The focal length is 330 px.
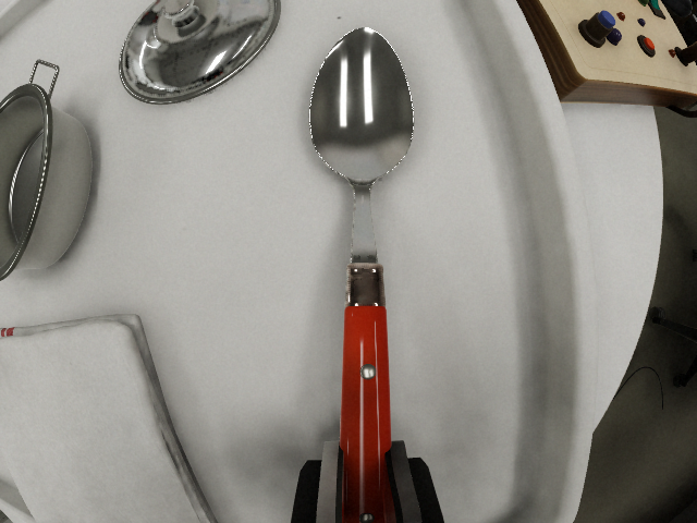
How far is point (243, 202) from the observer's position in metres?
0.124

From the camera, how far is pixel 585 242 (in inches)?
3.84

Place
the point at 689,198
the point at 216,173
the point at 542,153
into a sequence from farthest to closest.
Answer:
the point at 689,198 → the point at 216,173 → the point at 542,153

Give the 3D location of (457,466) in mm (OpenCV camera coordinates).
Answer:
(52, 97, 126)

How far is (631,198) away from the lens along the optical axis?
128 mm

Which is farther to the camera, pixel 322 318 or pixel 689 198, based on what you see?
pixel 689 198

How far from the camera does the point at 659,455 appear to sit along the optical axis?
0.854 m

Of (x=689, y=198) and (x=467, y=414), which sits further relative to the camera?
(x=689, y=198)

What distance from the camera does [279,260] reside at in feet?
0.408

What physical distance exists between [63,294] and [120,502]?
0.373 ft

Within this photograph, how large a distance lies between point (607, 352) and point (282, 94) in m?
0.202

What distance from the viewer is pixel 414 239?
0.408 ft

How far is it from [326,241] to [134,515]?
17.0cm

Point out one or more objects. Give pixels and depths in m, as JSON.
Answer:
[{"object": "red-handled utensil", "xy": [380, 114], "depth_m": 0.121}]

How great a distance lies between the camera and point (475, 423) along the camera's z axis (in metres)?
0.126

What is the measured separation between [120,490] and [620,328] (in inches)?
10.59

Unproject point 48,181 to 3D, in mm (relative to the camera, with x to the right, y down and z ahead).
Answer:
(-127, -34, 93)

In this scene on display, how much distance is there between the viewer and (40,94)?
8.5 cm
